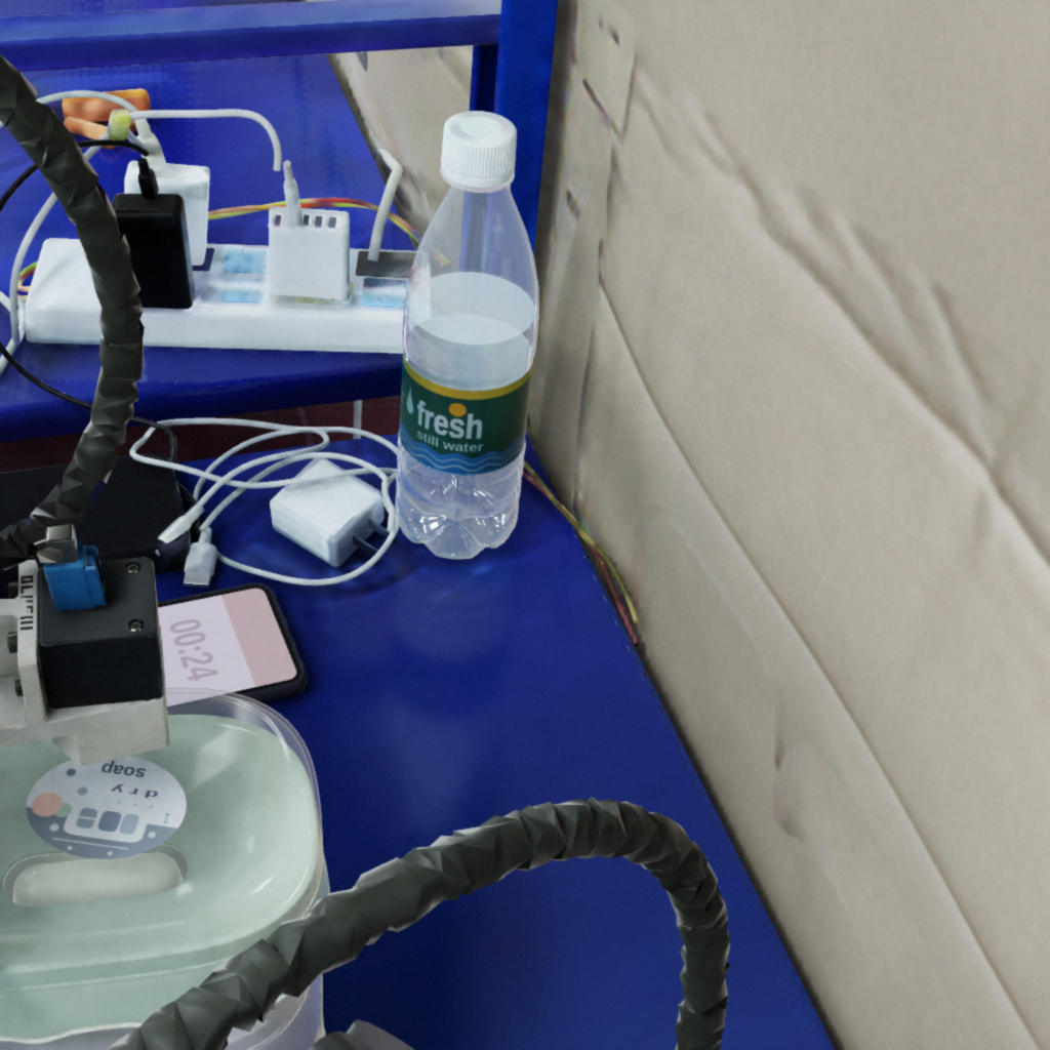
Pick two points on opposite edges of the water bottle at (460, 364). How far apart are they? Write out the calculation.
Real span: about 6.0 cm
Edge pixels: (403, 360), (532, 369)
Span in the image = sqrt((532 - 403)^2 + (369 - 360)^2) = 129 px
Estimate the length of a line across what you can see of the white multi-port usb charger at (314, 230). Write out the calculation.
Real span: about 4.5 cm
Edge pixels: (268, 230), (349, 230)
Span in the image = 349 - 268 = 81 px
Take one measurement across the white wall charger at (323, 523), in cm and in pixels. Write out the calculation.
Real span: about 5.4 cm
Edge pixels: (278, 531), (384, 514)
Span in the image = sqrt((384 - 278)^2 + (531 - 514)^2) = 107 px
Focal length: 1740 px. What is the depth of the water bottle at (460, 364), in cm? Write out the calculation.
Distance = focal length * real span / span in the image = 1740 * 6.0 / 129 = 80.9 cm
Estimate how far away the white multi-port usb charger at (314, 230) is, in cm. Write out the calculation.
Distance = focal length * real span / span in the image = 1740 * 4.5 / 81 = 96.7 cm
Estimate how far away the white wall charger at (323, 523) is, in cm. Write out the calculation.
Distance = focal length * real span / span in the image = 1740 * 5.4 / 107 = 87.8 cm
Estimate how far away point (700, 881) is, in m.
0.337
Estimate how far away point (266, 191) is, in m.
1.130
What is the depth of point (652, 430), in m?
0.772
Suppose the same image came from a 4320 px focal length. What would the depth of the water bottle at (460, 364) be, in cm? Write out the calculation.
Distance = focal length * real span / span in the image = 4320 * 6.0 / 129 = 200.9 cm
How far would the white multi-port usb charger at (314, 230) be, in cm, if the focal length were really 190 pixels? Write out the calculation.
Distance = focal length * real span / span in the image = 190 * 4.5 / 81 = 10.6 cm
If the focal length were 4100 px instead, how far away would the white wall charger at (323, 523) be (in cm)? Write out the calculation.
Distance = focal length * real span / span in the image = 4100 * 5.4 / 107 = 206.9 cm
